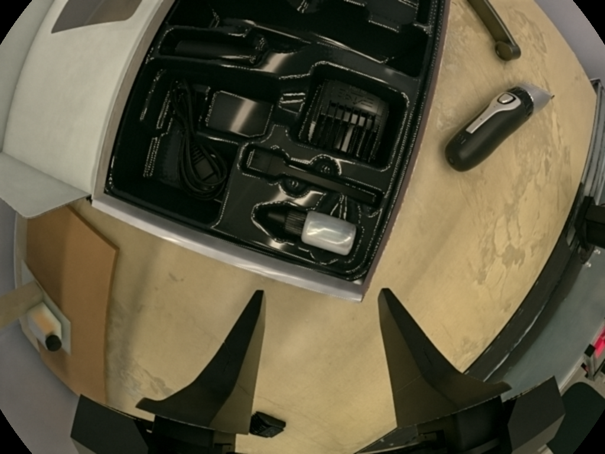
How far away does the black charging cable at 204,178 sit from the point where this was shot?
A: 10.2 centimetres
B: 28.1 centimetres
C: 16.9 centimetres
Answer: C: 16.9 centimetres
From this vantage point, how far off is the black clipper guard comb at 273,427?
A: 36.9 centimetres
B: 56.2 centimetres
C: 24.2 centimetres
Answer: C: 24.2 centimetres
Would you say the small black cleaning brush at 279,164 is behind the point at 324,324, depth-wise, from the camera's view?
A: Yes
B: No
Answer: B: No
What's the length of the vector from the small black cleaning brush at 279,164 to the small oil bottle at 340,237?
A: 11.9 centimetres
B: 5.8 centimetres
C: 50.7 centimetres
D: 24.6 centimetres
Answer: B: 5.8 centimetres
